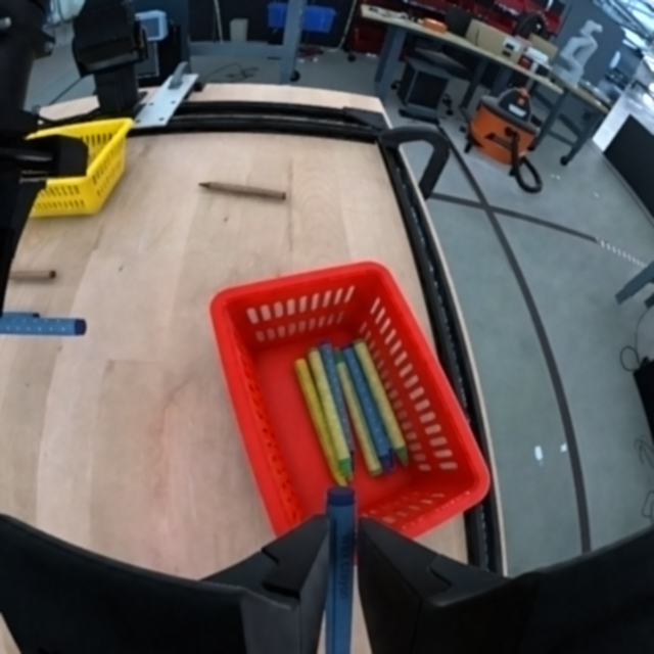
In camera coordinates, the surface at (507, 435) has a depth of 44.4 in.
In camera coordinates, the red basket at pixel (259, 382) has a depth of 8.6 in.
In camera coordinates, the yellow-green crayon at pixel (341, 455) has a depth of 7.5 in.
In camera coordinates, the blue crayon at pixel (376, 441) has a depth of 7.9 in.
In camera coordinates, the surface at (294, 391) has a depth of 8.7 in.
In camera coordinates, the surface at (470, 473) has a depth of 6.3 in.
Looking through the camera, the surface at (249, 220) is about 11.5 in away.
A straight line from the blue crayon at pixel (376, 441) to the red basket at pixel (259, 382) would be 3.4 in long.
